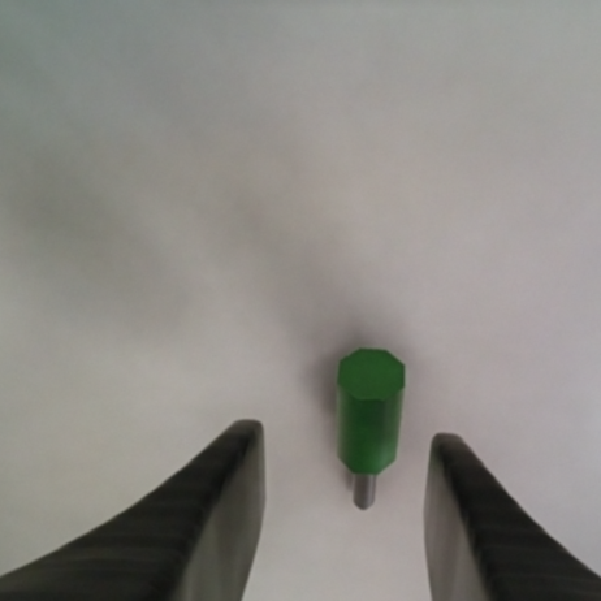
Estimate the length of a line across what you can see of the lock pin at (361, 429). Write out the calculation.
Real size: about 1.4 cm
Endpoints: (337, 429), (399, 429)
Size in the image = 399 - 337 = 62 px
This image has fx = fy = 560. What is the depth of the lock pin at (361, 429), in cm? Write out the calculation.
Depth = focal length * real size / size in the image = 560 * 1.4 / 62 = 12.6 cm
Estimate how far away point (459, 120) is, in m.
0.099
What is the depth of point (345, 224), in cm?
11.0
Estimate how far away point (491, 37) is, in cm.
9.1
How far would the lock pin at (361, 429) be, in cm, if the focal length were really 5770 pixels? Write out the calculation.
Depth = focal length * real size / size in the image = 5770 * 1.4 / 62 = 130.3 cm
